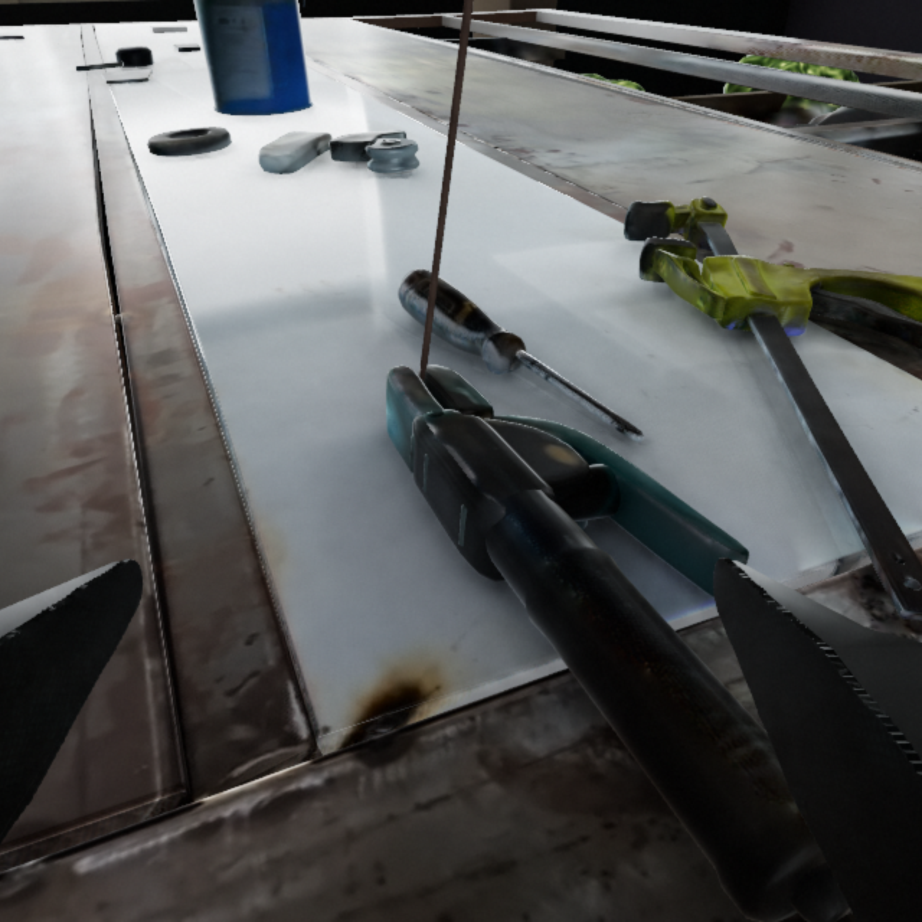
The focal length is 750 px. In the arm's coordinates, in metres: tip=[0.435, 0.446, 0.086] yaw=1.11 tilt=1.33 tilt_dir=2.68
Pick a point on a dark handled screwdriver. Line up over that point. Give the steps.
Dark handled screwdriver: pixel (457, 311)
Going straight down, the gripper lands: below the image
Offset right in the image ~ -0.005 m
Offset up in the image ~ 0.352 m
Image right, in the arm's axes = (cos(yaw), sin(yaw)) = (cos(1.11), sin(1.11)) = (0.445, 0.896)
Image up, in the arm's axes = (-sin(yaw), cos(yaw)) = (-0.896, 0.445)
Move = offset right * image right + offset up * image up = -0.005 * (0.445, 0.896) + 0.352 * (-0.896, 0.445) = (-0.318, 0.152) m
Goal = tip + move = (0.435, 0.446) + (-0.318, 0.152) = (0.117, 0.598) m
Distance to move = sqrt((-0.318)**2 + 0.152**2) = 0.352 m
Already lined up (within 0.02 m)? 0.352 >= 0.02, so no
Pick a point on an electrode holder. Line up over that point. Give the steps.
Electrode holder: pixel (712, 755)
Going straight down, the gripper lands: below the image
Offset right in the image ~ 0.071 m
Offset up in the image ~ 0.033 m
Image right, in the arm's axes = (cos(yaw), sin(yaw)) = (cos(1.11), sin(1.11)) = (0.445, 0.896)
Image up, in the arm's axes = (-sin(yaw), cos(yaw)) = (-0.896, 0.445)
Move = offset right * image right + offset up * image up = 0.071 * (0.445, 0.896) + 0.033 * (-0.896, 0.445) = (0.002, 0.078) m
Goal = tip + move = (0.435, 0.446) + (0.002, 0.078) = (0.437, 0.524) m
Distance to move = sqrt(0.002**2 + 0.078**2) = 0.078 m
Already lined up (within 0.02 m)? 0.078 >= 0.02, so no
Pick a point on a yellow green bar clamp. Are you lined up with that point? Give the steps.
Yellow green bar clamp: pixel (774, 310)
Going straight down, the gripper lands: below the image
Offset right in the image ~ 0.201 m
Offset up in the image ~ 0.370 m
Image right, in the arm's axes = (cos(yaw), sin(yaw)) = (cos(1.11), sin(1.11)) = (0.445, 0.896)
Image up, in the arm's axes = (-sin(yaw), cos(yaw)) = (-0.896, 0.445)
Move = offset right * image right + offset up * image up = 0.201 * (0.445, 0.896) + 0.370 * (-0.896, 0.445) = (-0.242, 0.345) m
Goal = tip + move = (0.435, 0.446) + (-0.242, 0.345) = (0.193, 0.791) m
Distance to move = sqrt((-0.242)**2 + 0.345**2) = 0.421 m
Lined up (within 0.02 m)? 0.421 >= 0.02, so no
